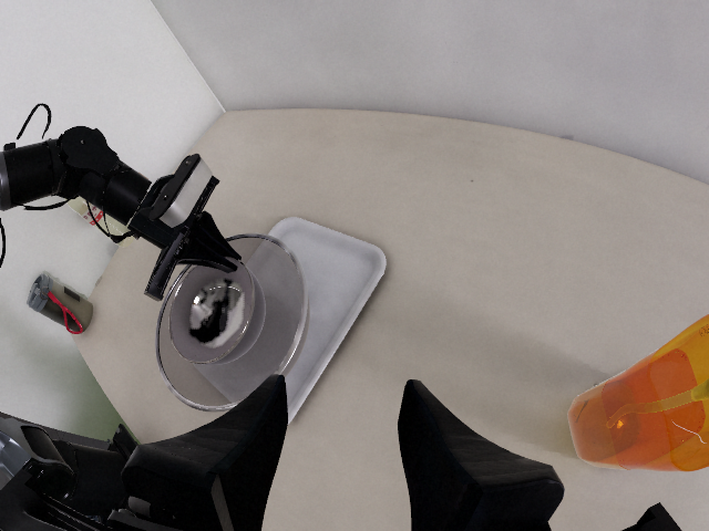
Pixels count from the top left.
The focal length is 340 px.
From the viewpoint of this shot, is the flask @ [59, 295] under 30 centimetres away? (Y/N)
Answer: N
the spot at [201, 256] or the spot at [42, 184] nearer to camera
Answer: spot at [42, 184]
From this vantage point, how far off is the spot at [680, 174]? (Unit: centimetres)
Answer: 33.4
Is it the case that the spot at [532, 374] lies farther from the camera than the spot at [194, 329]? (Y/N)
Answer: N
